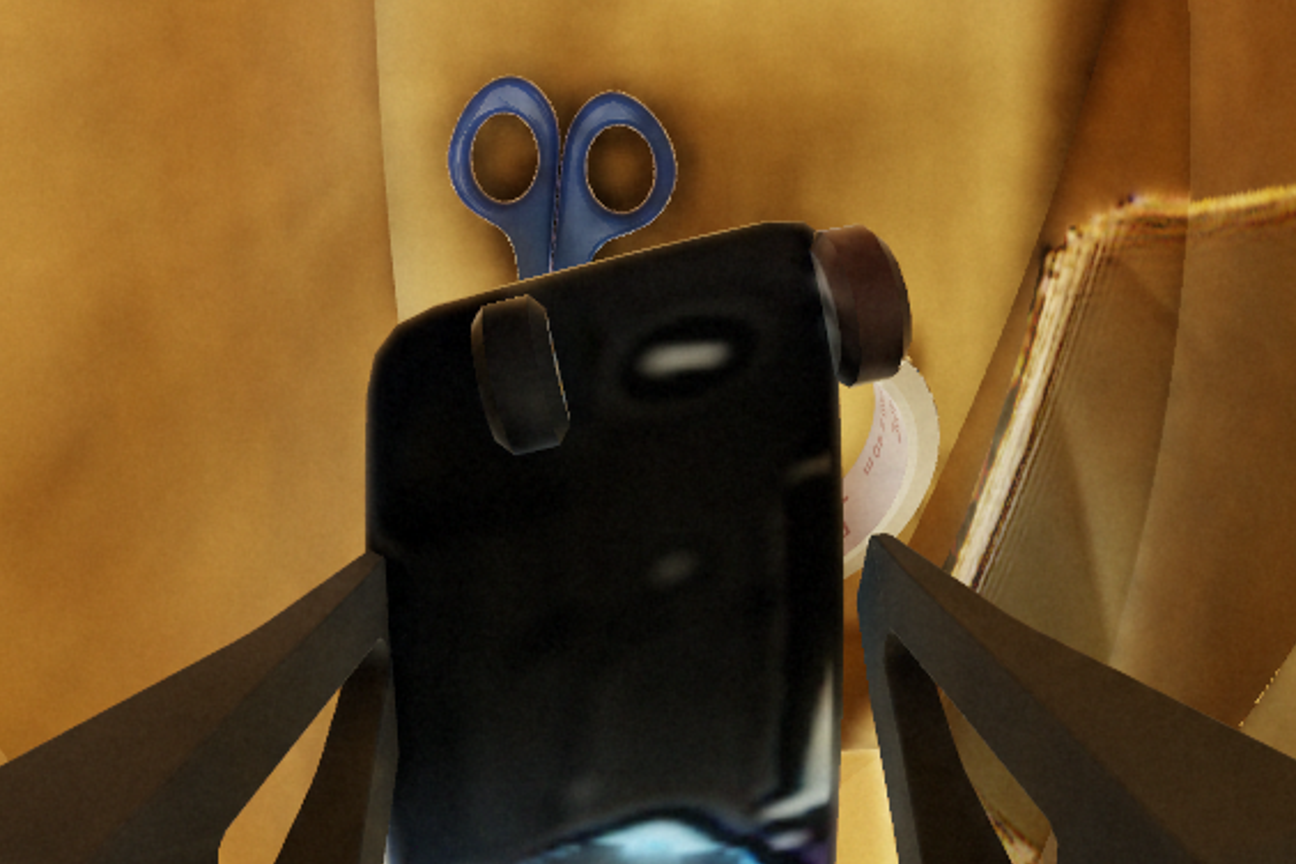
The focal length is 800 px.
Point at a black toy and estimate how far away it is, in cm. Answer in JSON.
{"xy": [646, 444], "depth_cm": 10.3}
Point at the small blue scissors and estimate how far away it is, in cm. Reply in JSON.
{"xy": [582, 242], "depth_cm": 18.6}
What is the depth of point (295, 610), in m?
0.084
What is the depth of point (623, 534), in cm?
10.3
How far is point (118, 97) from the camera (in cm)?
9.4
